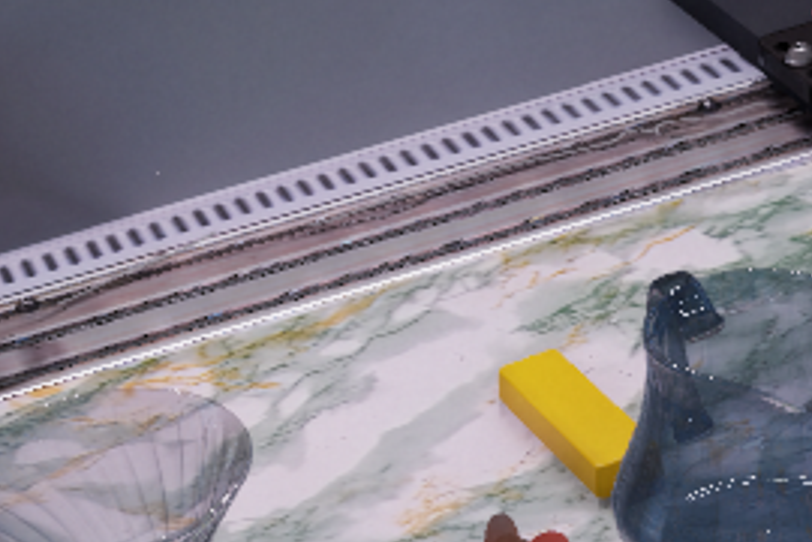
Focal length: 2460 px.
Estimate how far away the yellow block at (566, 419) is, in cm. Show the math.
Actual size ≈ 3.2 cm
Endpoints: (544, 442), (598, 388)
Size in pixels = √((598 − 544)² + (442 − 388)²) = 76 px
Depth = focal length × actual size / size in pixels = 2460 × 3.2 / 76 = 103.6 cm
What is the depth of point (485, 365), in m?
1.059
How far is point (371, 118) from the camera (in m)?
1.268
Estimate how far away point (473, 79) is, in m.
1.287
